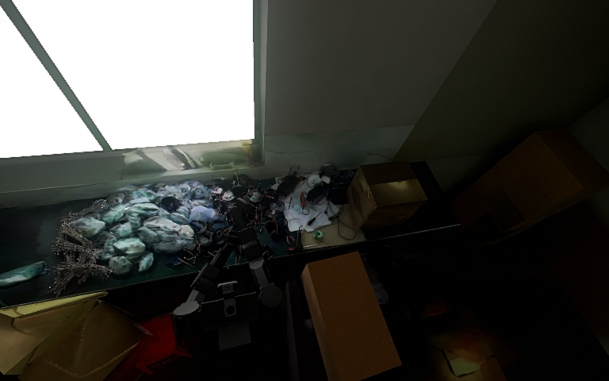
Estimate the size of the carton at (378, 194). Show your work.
Real size ≈ 57.2 cm
Opposite edges: (348, 200), (421, 187)
Apparent size = √((421 - 348)² + (200 - 187)²) = 74 px
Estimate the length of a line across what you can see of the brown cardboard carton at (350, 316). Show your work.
Real size ≈ 37.8 cm
Opposite edges: (314, 327), (380, 309)
Apparent size = √((380 - 314)² + (327 - 309)²) = 68 px
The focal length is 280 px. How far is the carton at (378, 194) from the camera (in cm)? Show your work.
Distance = focal length × real size / apparent size = 280 × 57.2 / 74 = 216.4 cm
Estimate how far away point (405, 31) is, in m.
1.47
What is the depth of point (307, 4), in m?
1.24
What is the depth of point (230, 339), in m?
1.36
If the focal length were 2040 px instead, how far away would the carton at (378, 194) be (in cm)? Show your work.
Distance = focal length × real size / apparent size = 2040 × 57.2 / 74 = 1576.9 cm
